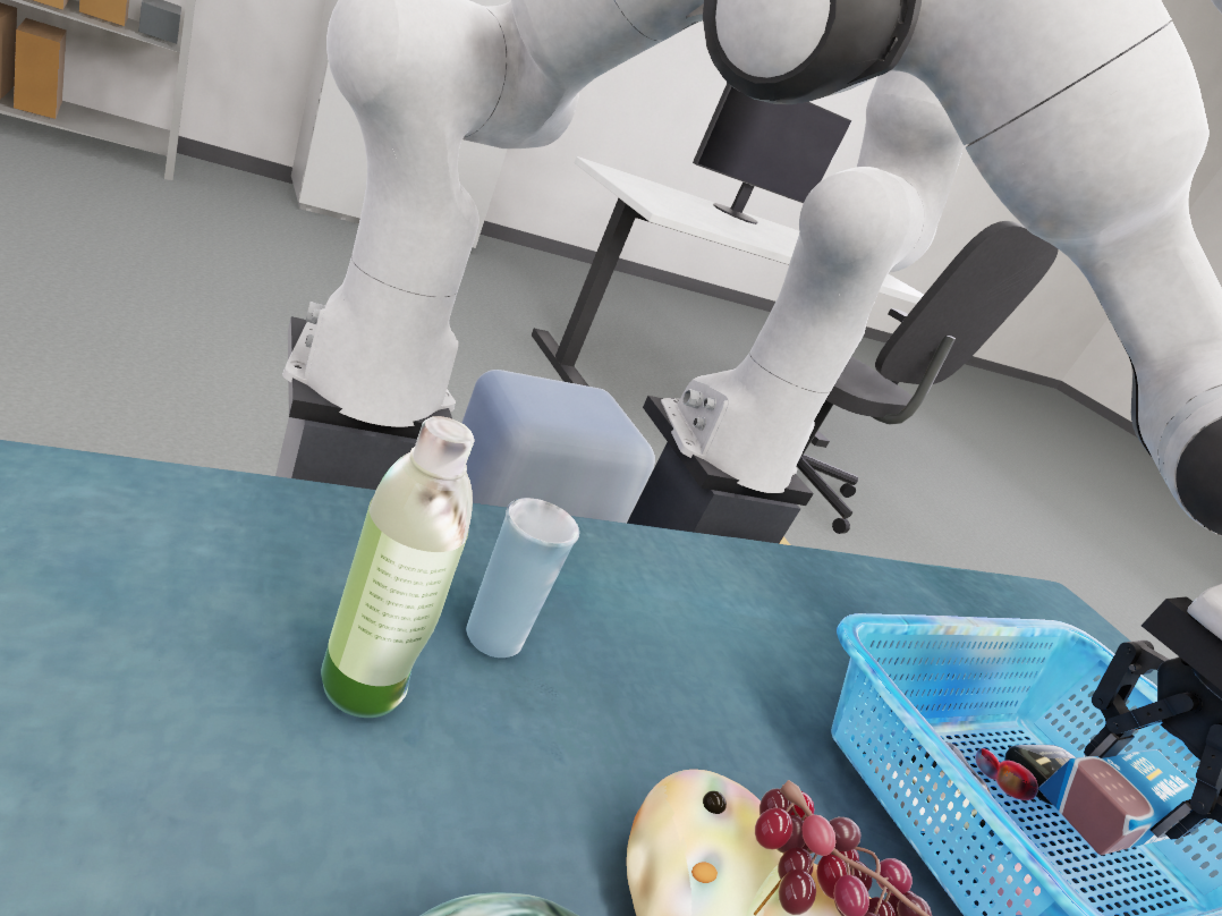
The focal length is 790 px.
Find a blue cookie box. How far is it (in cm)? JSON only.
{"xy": [1102, 804], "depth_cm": 57.8}
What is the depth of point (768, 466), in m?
0.994
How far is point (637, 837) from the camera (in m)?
0.456
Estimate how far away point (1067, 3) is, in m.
0.413
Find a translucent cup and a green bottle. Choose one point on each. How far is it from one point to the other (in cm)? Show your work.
Translucent cup: at (506, 610), depth ~ 57.4 cm
Green bottle: at (436, 522), depth ~ 43.5 cm
Offset across the image ~ 8.1 cm
Depth offset = 57.4 - 43.5 = 13.9 cm
Distance = sqrt(offset across the image**2 + depth offset**2) = sqrt(8.1**2 + 13.9**2) = 16.1 cm
